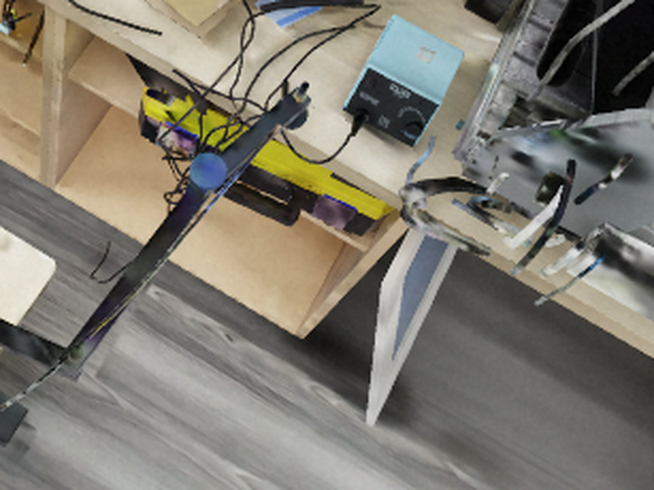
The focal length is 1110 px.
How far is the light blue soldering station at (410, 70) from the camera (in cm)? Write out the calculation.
Physical size: about 14.7 cm
Edge pixels: (379, 129), (430, 34)
Size in the image = sqrt((430 - 379)^2 + (129 - 34)^2) = 108 px
Distance = focal length * physical size / size in the image = 1110 * 14.7 / 108 = 151.1 cm
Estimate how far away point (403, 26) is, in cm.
149.5
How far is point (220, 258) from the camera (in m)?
2.234
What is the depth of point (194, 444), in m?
2.207
